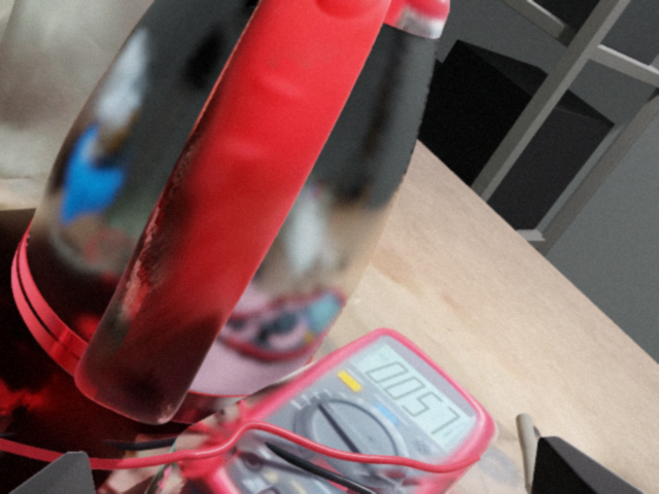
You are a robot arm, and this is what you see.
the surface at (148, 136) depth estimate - 288 mm
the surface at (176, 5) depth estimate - 289 mm
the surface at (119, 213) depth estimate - 297 mm
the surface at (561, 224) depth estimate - 1672 mm
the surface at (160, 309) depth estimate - 226 mm
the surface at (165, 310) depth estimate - 226 mm
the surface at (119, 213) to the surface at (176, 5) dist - 83 mm
